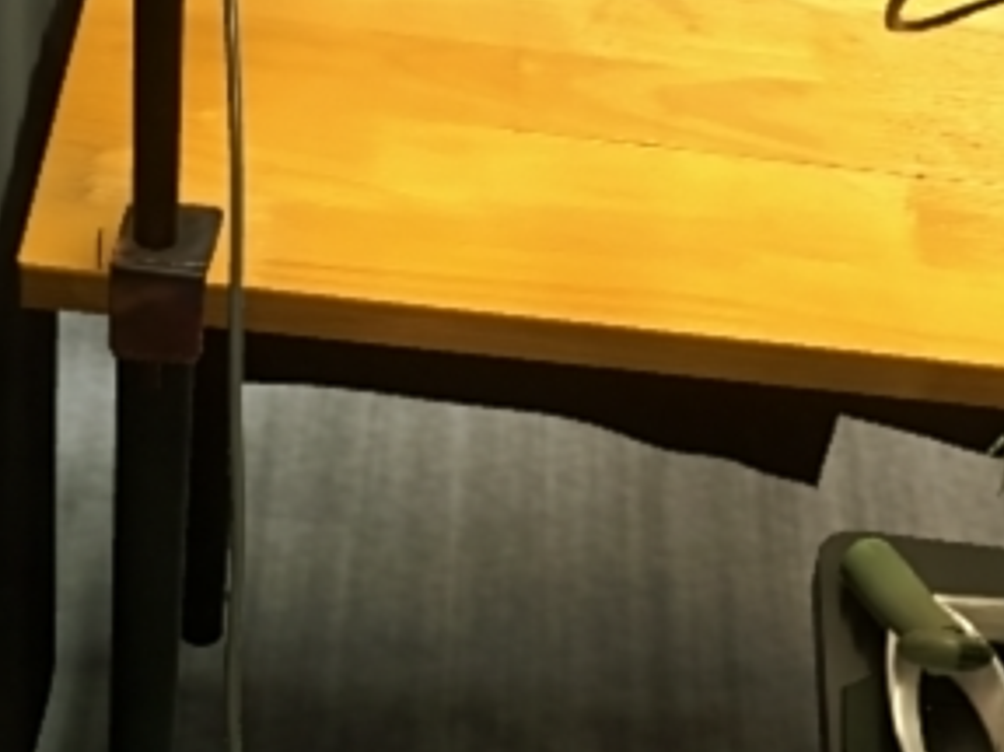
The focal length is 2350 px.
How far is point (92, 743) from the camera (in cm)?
195.5
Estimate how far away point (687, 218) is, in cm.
116.8
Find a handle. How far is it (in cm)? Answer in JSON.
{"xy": [967, 655], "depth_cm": 94.3}
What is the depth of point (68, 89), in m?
1.177
